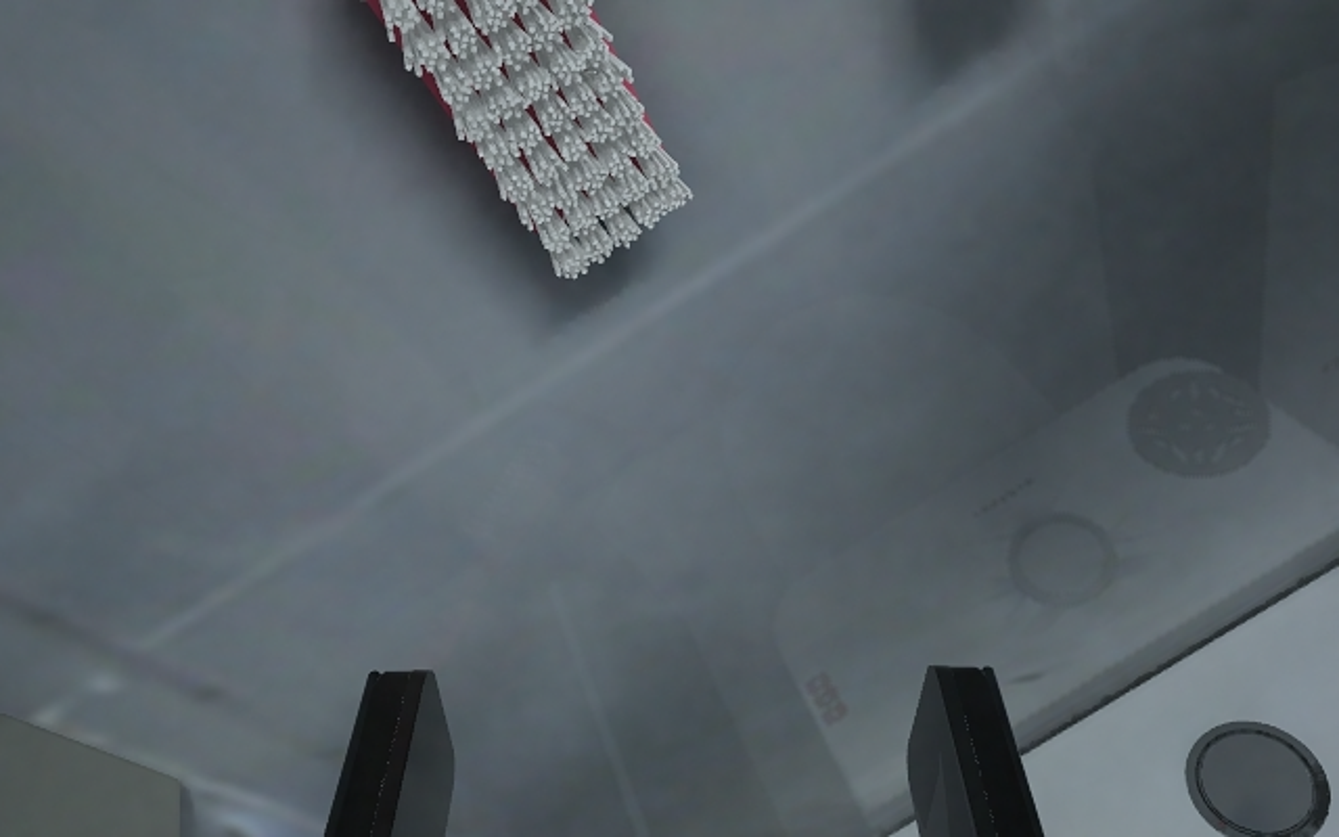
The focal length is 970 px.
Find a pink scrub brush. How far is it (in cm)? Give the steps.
Pixel: (574, 84)
Edges: (469, 144), (612, 39)
Span in the image = √((612 - 469)² + (144 - 39)²) = 177 px
Real span ≈ 3.6 cm
Distance = focal length × real span / span in the image = 970 × 3.6 / 177 = 19.7 cm
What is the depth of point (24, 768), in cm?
26.6
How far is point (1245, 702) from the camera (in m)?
0.54
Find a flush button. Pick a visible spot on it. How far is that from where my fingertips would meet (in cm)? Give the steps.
Where the fingertips would meet: pixel (679, 686), depth ≈ 11.9 cm
Flush button: pixel (1250, 775), depth ≈ 51.2 cm
Forward = object depth - fingertip depth = 51.2 - 11.9 = 39.3 cm
Right of the fingertips ≈ 30.6 cm
Down from the fingertips ≈ 15.5 cm
Straight-line distance = √(forward² + right² + down²) = √(39.3² + 30.6² + 15.5²) = 52.2 cm
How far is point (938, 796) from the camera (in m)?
0.11
